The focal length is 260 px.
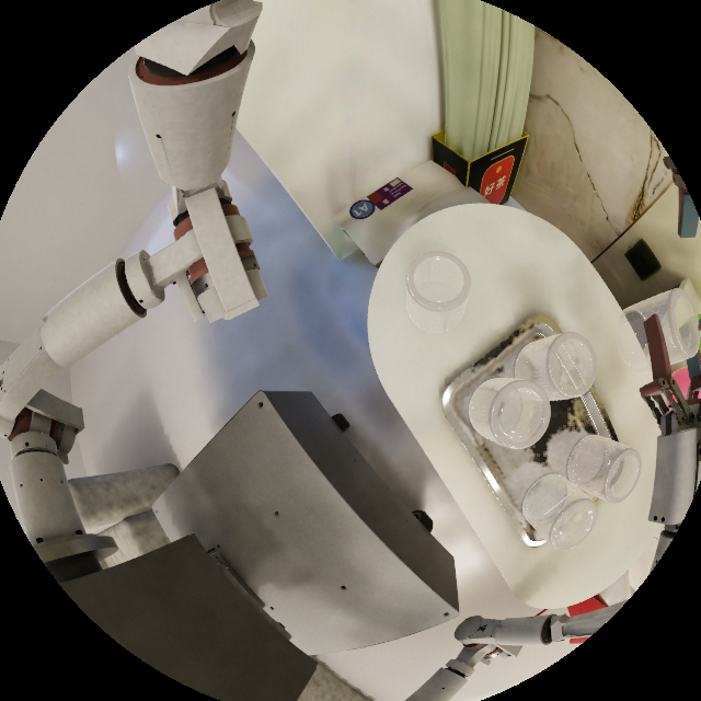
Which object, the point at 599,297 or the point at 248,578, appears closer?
the point at 599,297

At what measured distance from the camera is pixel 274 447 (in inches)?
15.36

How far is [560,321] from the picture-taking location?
11.14 inches

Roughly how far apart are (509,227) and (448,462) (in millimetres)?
366

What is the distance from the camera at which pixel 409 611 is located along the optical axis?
27.8cm

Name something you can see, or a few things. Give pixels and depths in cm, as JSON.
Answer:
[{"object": "clear glass", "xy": [520, 412], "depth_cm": 21.0}]

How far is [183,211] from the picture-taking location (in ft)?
0.567

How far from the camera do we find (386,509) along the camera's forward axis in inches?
16.29

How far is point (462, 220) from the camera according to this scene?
344 millimetres

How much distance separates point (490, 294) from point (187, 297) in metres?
0.369

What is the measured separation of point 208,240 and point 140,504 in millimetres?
1073

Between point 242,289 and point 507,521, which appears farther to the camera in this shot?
point 507,521

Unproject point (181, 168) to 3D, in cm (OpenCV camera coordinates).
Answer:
(-9.3, -10.0, 9.4)

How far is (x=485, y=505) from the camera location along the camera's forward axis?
0.277 meters

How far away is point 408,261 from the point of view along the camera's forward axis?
36.0 cm

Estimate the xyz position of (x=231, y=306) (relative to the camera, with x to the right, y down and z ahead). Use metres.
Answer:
(-0.094, -0.035, 0.187)

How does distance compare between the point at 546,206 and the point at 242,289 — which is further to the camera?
the point at 546,206

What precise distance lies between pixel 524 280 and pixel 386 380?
0.252 meters
